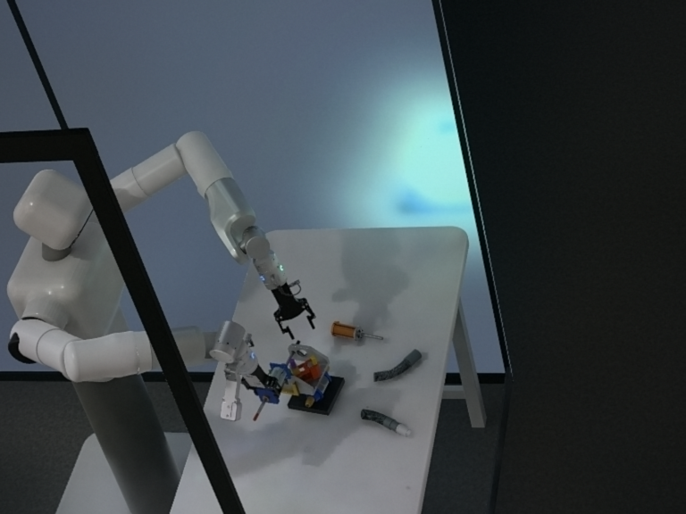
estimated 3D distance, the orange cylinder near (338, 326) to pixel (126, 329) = 0.54 m
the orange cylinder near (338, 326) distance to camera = 3.86 m
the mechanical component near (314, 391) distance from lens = 3.67 m
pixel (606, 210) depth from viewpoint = 5.11 m
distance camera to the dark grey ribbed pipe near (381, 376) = 3.73 m
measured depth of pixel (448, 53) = 3.79 m
